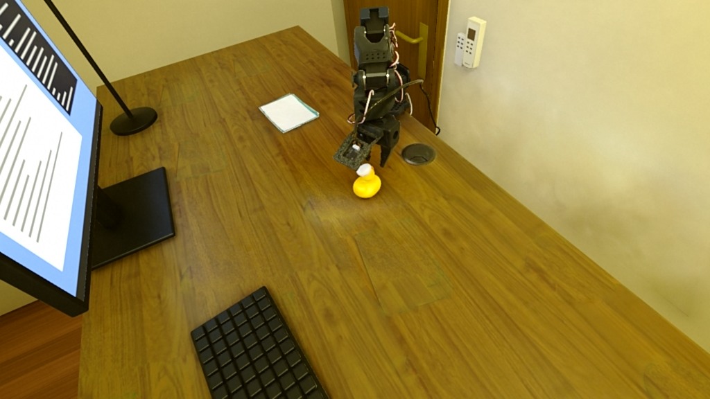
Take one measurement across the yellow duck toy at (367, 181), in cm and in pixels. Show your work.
Real span ~ 6.2 cm
Edges: (364, 197), (371, 165)
Apparent span = sqrt((371 - 364)**2 + (197 - 165)**2) = 33 px
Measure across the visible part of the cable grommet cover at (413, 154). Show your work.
Real span ~ 6.9 cm
Edges: (401, 154), (435, 154)
Apparent span = 435 - 401 = 34 px
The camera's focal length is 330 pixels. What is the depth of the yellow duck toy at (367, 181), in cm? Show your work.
Depth = focal length * real span / apparent span = 330 * 6.2 / 33 = 62.0 cm
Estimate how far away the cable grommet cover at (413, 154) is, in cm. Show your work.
Depth = focal length * real span / apparent span = 330 * 6.9 / 34 = 67.0 cm
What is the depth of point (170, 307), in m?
0.509
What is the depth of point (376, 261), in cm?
52.6
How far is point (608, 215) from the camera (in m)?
0.945
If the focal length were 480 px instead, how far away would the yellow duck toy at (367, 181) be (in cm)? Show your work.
Depth = focal length * real span / apparent span = 480 * 6.2 / 33 = 90.2 cm
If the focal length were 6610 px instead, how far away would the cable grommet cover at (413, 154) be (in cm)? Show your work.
Depth = focal length * real span / apparent span = 6610 * 6.9 / 34 = 1341.4 cm
